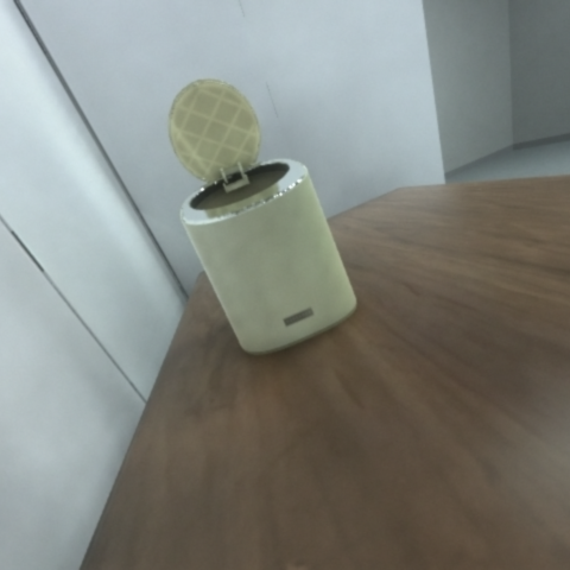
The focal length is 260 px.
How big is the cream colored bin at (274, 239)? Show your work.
Physical span ≈ 27.8 cm
Edge pixels: (192, 82), (309, 338)
Apparent span = √((309 - 192)² + (338 - 82)²) = 281 px
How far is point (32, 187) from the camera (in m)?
0.31
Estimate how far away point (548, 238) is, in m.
0.24
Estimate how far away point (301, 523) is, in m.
0.12
